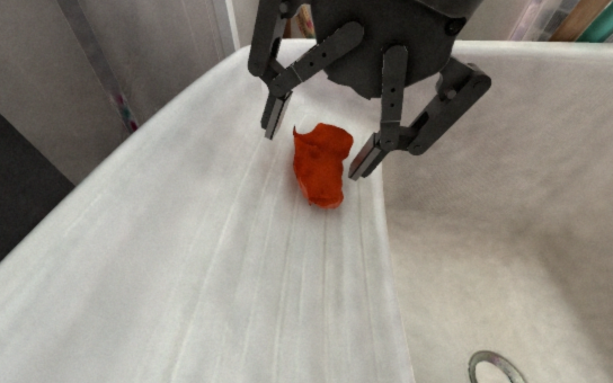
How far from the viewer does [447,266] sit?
39.9 cm

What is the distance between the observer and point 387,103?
147mm

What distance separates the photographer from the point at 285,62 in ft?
0.891

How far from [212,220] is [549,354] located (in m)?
0.434

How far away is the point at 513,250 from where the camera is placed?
0.391 metres

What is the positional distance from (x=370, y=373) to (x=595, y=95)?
1.145 ft

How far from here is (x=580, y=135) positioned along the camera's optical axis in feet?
0.930

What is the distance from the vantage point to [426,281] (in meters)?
0.384

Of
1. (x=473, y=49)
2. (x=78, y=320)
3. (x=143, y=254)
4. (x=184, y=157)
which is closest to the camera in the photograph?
(x=78, y=320)

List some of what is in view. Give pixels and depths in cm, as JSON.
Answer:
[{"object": "red cloth", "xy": [326, 149], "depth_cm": 21.0}]

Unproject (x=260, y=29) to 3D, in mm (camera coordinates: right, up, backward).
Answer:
(-28, 97, -139)

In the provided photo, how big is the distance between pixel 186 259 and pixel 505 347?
1.353 feet

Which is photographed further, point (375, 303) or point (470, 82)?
point (375, 303)

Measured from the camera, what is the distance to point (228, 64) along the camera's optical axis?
219 millimetres

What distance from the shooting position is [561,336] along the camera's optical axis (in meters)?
0.321

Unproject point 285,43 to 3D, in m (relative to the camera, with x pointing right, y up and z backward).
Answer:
(-0.025, 0.167, -0.262)

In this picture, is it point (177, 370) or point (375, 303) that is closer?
point (177, 370)

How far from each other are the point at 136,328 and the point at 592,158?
0.449 meters
